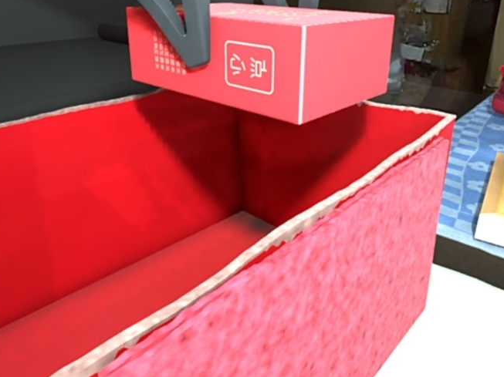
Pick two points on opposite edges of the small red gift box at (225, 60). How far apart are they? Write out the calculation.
Real size ≈ 13.8 cm
Edge pixels: (130, 53), (388, 73)
Size in pixels = √((388 - 130)² + (73 - 53)²) = 259 px
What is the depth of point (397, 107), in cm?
27.2
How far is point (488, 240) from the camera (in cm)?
38.8
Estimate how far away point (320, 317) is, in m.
0.16
